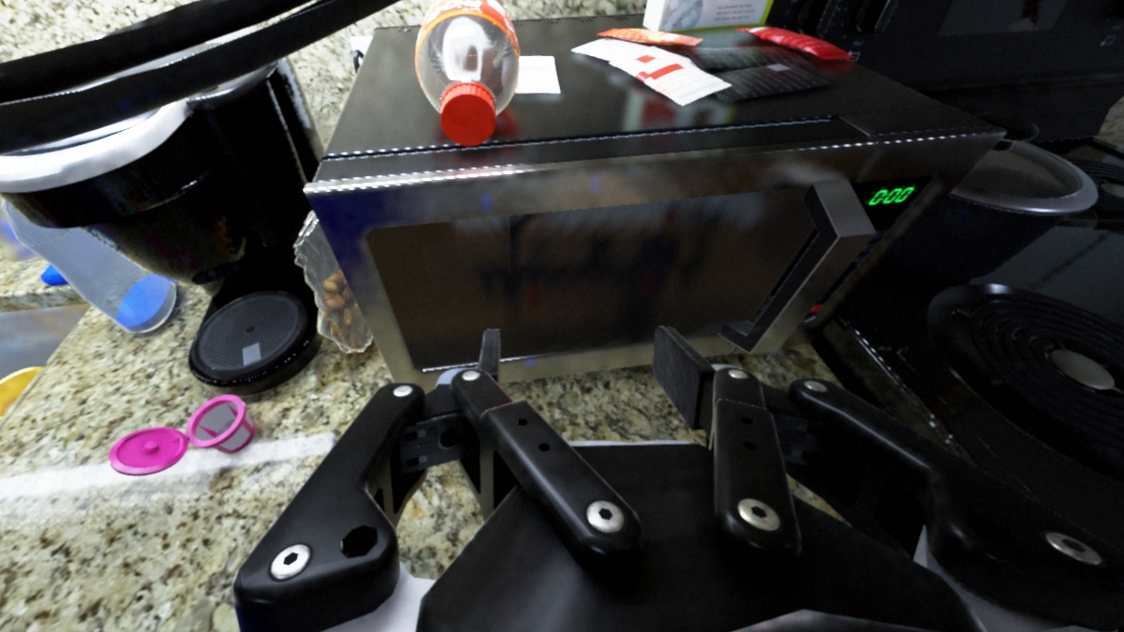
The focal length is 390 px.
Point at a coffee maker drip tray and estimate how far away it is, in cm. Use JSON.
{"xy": [242, 339], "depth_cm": 45.4}
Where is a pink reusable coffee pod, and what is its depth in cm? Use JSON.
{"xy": [155, 449], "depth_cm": 34.5}
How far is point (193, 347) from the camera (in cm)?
44.6
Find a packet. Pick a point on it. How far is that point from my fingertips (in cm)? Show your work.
Where the fingertips would meet: pixel (576, 344), depth ~ 16.6 cm
Packet: pixel (756, 59), depth ~ 36.5 cm
Ahead = object depth - fingertip depth = 36.5 - 16.6 = 19.9 cm
Right of the fingertips ~ 20.1 cm
Down from the fingertips ~ -22.3 cm
Total distance = sqrt(ahead**2 + right**2 + down**2) = sqrt(19.9**2 + 20.1**2 + (-22.3)**2) = 36.0 cm
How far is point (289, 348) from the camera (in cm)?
44.8
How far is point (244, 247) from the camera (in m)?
0.397
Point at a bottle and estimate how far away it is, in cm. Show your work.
Position in the image: (464, 14)
Edges: (417, 43), (517, 43)
Size in the image = 517 - 417 = 100 px
True size ~ 6.6 cm
Depth = focal length * true size / size in the image = 390 * 6.6 / 100 = 25.7 cm
